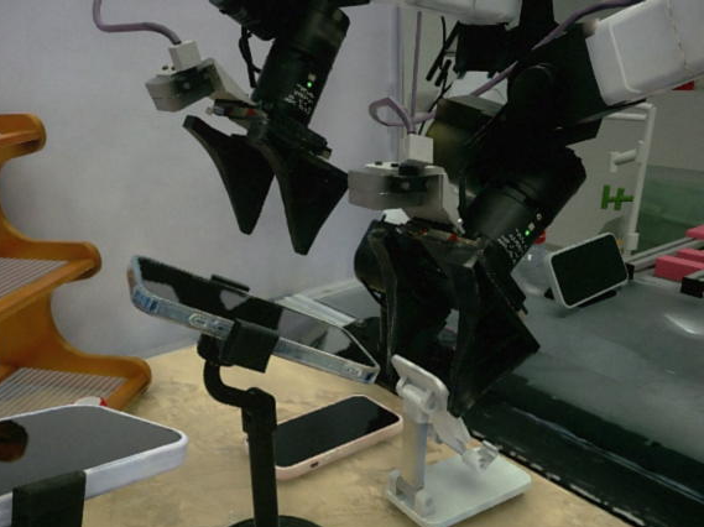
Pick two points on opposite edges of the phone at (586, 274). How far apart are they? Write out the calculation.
True size ≈ 7.8 cm
Endpoints: (575, 243), (595, 296)
Size in the image = √((595 − 575)² + (296 − 243)²) = 57 px
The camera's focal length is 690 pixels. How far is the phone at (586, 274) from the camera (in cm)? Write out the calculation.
Depth = focal length × true size / size in the image = 690 × 7.8 / 57 = 94.4 cm
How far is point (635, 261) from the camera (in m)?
1.050
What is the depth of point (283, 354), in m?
0.375
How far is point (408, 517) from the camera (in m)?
0.558
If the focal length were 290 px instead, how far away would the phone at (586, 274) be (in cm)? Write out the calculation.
Depth = focal length × true size / size in the image = 290 × 7.8 / 57 = 39.7 cm
